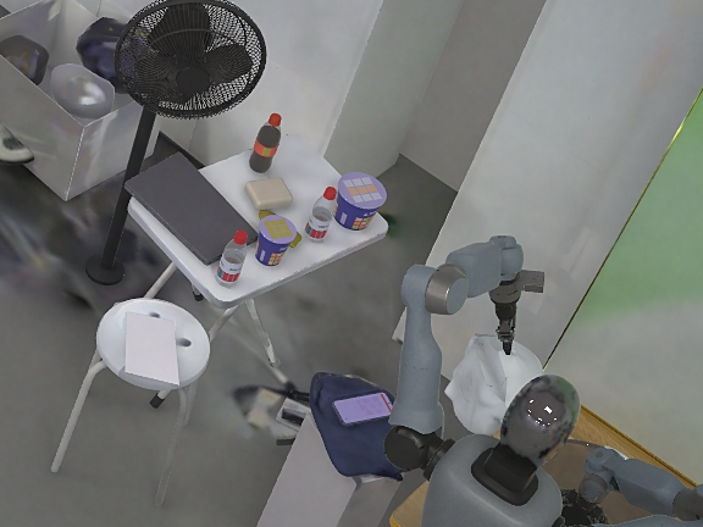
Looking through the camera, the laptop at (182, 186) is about 4.95 m away.
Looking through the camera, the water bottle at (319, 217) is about 4.91 m away.
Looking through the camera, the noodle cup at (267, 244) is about 4.80 m away.
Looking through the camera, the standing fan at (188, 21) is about 4.90 m away.
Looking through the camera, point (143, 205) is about 4.88 m away.
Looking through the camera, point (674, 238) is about 4.40 m away.
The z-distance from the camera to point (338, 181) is 5.01 m.
